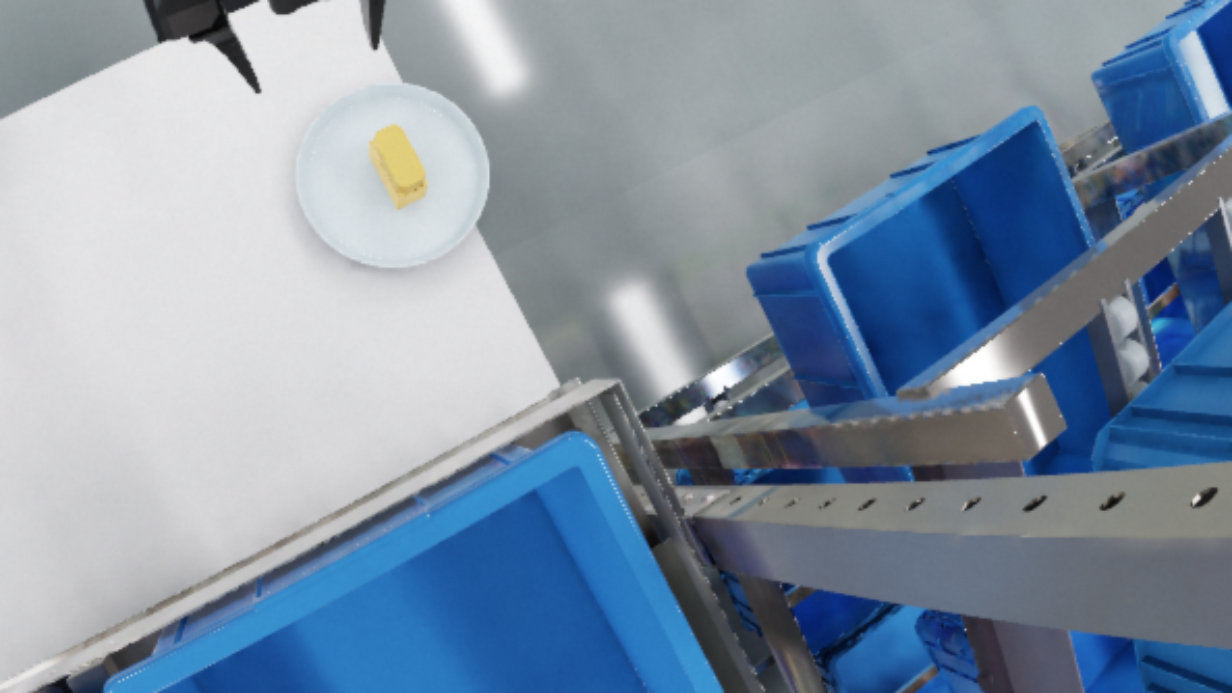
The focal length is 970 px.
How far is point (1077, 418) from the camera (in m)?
1.12
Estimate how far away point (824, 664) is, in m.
1.34
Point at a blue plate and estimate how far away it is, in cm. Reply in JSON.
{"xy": [330, 162], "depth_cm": 89.4}
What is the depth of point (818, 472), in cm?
150.6
